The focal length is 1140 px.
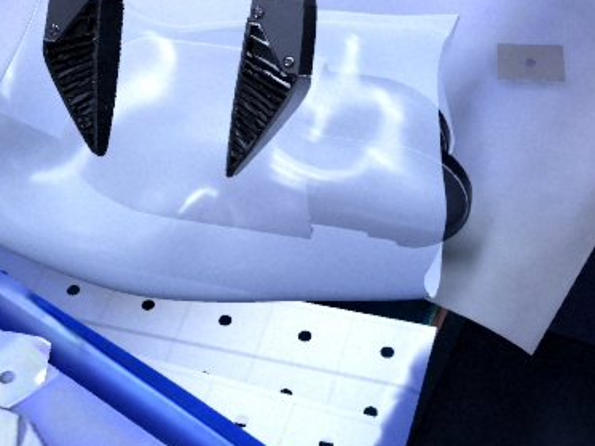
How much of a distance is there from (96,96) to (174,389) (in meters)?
0.170

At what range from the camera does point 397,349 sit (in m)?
0.645

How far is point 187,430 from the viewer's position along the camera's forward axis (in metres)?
0.589

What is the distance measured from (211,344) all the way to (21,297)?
11.1 cm

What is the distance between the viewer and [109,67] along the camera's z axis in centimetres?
51.5

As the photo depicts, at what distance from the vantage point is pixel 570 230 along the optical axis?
27.54 inches

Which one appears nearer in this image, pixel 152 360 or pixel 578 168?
pixel 152 360

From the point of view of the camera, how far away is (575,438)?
1053mm

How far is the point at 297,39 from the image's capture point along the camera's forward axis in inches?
18.88

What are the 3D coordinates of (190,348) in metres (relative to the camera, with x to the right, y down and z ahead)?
(-0.061, 0.072, 0.655)

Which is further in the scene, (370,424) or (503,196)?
(503,196)

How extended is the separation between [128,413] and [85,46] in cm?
21.2

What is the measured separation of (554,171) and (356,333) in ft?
0.580

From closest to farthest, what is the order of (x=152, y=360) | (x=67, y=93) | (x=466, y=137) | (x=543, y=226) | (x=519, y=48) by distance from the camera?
(x=67, y=93) < (x=152, y=360) < (x=543, y=226) < (x=466, y=137) < (x=519, y=48)

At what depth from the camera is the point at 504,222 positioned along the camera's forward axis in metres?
0.699

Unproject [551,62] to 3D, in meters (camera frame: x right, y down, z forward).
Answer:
(0.175, -0.111, 0.786)

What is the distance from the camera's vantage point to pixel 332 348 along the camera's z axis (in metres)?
0.649

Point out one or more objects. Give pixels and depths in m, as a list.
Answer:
- light grey square (514, 56): 0.792 m
